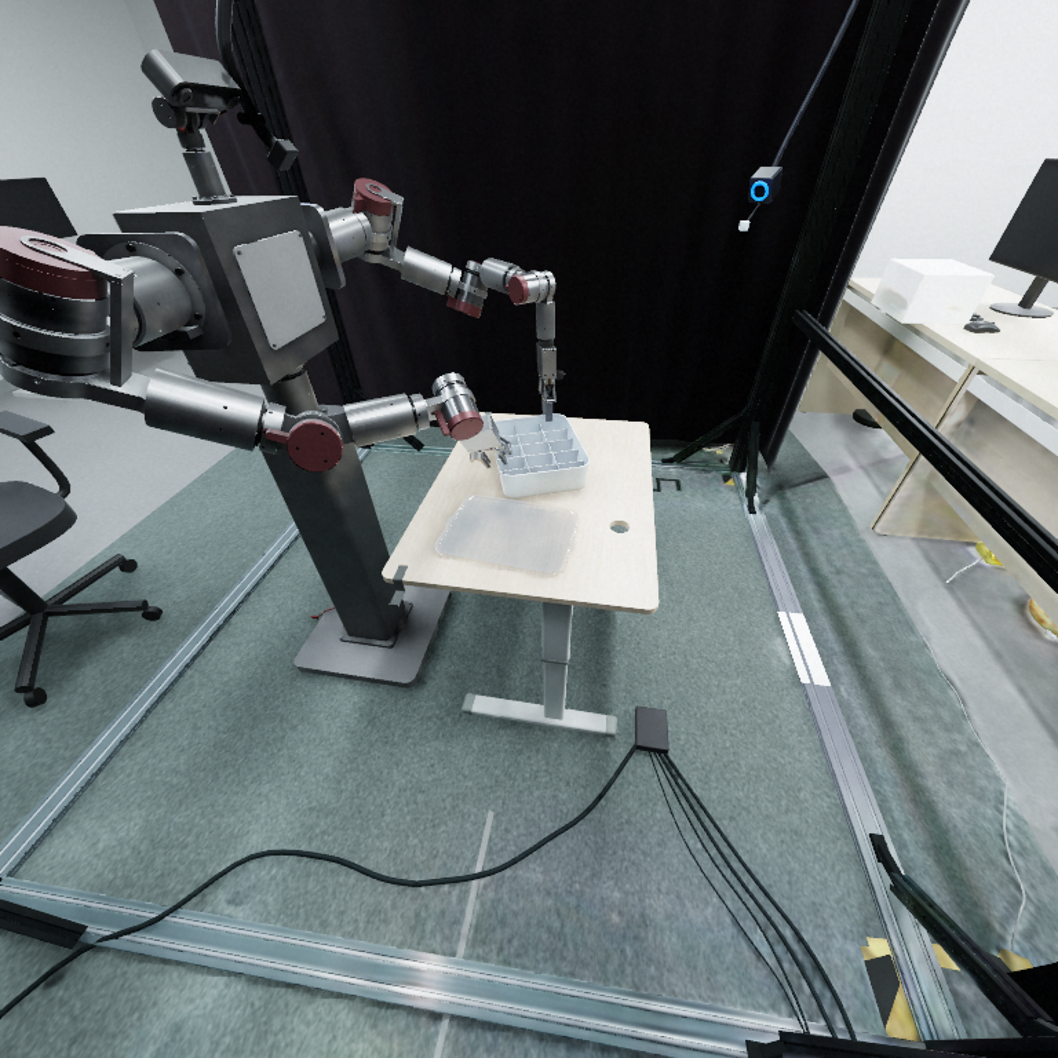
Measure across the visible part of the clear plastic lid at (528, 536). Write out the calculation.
Real size ≈ 32.2 cm
Endpoints: (445, 523), (575, 544)
Size in pixels = sqrt((575 - 445)^2 + (544 - 523)^2) = 132 px
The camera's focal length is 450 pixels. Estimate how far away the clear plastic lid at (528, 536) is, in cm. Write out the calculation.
Depth = focal length * real size / size in pixels = 450 * 32.2 / 132 = 109.8 cm
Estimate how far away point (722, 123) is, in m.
1.599
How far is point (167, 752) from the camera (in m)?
1.291
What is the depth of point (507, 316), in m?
2.168
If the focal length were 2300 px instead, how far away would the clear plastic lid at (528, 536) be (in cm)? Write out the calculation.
Depth = focal length * real size / size in pixels = 2300 * 32.2 / 132 = 561.1 cm
